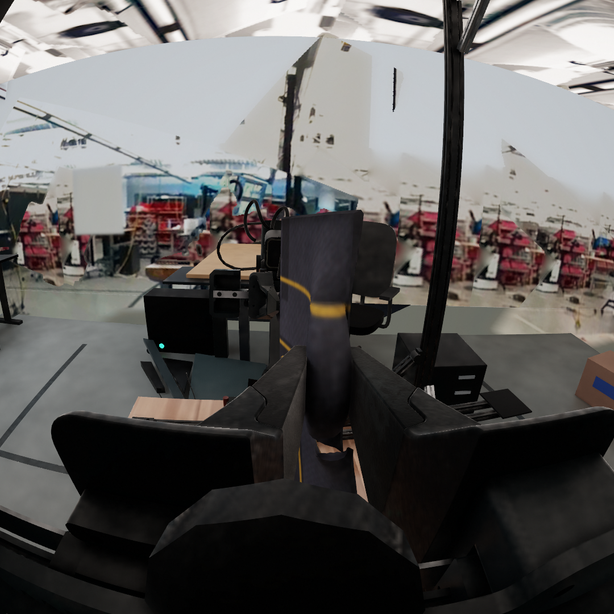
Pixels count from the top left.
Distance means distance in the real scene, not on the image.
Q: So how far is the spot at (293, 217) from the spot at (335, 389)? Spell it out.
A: nine centimetres
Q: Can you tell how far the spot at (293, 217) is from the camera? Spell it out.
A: sixteen centimetres
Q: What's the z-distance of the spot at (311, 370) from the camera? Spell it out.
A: ten centimetres
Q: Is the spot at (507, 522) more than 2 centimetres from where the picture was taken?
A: yes
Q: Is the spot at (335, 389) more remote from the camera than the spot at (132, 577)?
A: yes
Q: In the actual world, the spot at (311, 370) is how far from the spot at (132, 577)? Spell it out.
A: seven centimetres
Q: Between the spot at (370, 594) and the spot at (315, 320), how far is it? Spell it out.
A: eight centimetres
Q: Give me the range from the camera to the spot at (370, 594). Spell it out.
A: two centimetres
